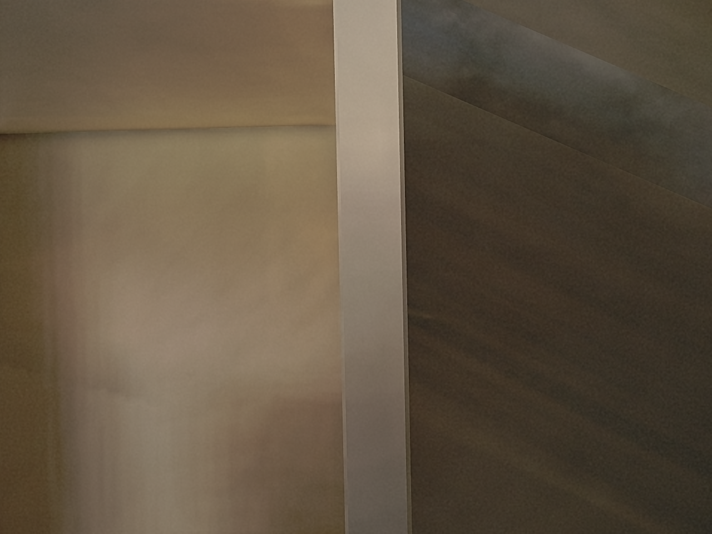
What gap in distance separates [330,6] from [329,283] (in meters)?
0.07

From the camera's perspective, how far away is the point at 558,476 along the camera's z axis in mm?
161

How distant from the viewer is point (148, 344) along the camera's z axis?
140mm

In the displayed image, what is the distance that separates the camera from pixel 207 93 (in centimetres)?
10.9

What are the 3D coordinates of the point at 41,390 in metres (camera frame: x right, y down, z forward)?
(-0.071, 0.028, 0.141)

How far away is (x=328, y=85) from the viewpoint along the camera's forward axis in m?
0.11

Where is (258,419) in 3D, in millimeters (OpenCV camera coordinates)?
(-22, 34, 140)

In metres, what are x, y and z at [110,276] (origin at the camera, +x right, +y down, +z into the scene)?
(-0.055, 0.002, 0.140)

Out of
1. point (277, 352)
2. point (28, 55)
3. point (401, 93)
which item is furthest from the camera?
point (277, 352)

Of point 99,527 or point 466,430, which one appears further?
point 466,430

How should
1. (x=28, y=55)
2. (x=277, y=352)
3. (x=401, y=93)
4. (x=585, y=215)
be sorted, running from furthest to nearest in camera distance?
(x=585, y=215) > (x=277, y=352) > (x=28, y=55) > (x=401, y=93)

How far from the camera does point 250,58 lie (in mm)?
91

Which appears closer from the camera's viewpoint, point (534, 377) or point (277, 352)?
point (277, 352)

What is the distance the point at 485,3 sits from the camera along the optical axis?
0.16 meters

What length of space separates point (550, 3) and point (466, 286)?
75mm

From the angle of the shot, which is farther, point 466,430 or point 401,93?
point 466,430

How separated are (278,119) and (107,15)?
6.0 cm

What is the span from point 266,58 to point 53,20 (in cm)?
2.8

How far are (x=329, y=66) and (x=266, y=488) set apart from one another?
0.09 meters

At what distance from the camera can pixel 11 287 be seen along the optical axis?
140 mm

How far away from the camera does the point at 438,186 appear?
160 mm

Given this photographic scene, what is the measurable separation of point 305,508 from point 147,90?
94mm

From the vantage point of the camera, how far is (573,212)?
15.9 centimetres
